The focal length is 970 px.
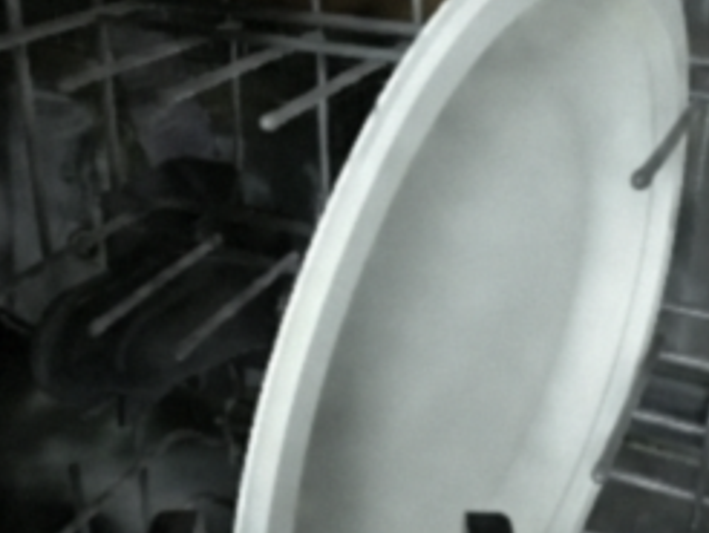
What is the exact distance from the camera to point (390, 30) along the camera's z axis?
0.299 meters

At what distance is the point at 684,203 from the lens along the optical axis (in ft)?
2.212

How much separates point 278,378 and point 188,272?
243mm

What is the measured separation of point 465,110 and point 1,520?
0.604m

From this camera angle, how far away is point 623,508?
1.053 metres

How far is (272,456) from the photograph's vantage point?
0.126 m

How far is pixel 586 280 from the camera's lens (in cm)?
25.6

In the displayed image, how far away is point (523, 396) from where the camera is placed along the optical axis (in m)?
0.246

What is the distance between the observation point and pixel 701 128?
0.652 metres

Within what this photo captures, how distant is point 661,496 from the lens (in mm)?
1025

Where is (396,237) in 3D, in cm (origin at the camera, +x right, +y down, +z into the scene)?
(0.7, -0.5, 17.0)

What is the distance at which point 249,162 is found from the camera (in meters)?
0.684

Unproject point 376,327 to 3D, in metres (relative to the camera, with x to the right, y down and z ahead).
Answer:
(0.004, 0.011, 0.173)

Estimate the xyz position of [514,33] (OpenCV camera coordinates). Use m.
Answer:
(0.030, -0.044, 0.181)
